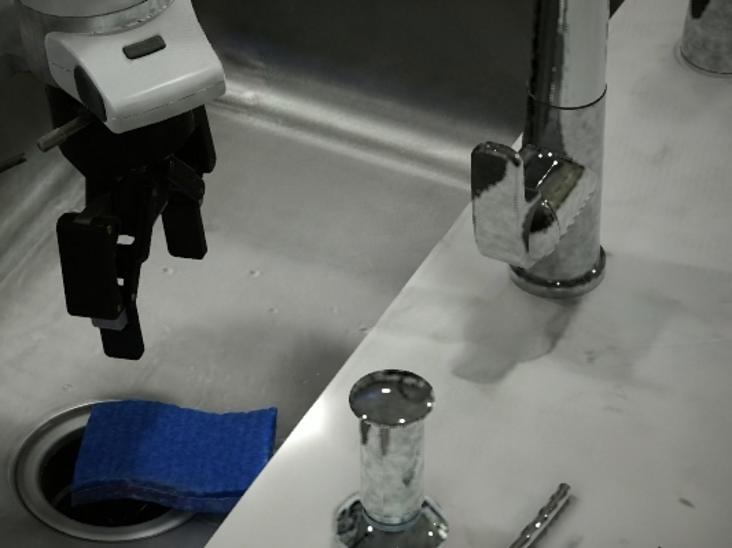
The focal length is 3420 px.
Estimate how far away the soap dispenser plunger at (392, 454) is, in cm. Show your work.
True size ≈ 6.9 cm
Edge pixels: (392, 369), (392, 517)
Size in pixels = 517 − 369 = 148 px
Distance = focal length × true size ÷ size in pixels = 3420 × 6.9 ÷ 148 = 159.4 cm
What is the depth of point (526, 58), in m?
2.12
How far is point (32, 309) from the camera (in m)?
2.07
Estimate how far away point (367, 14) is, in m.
2.16
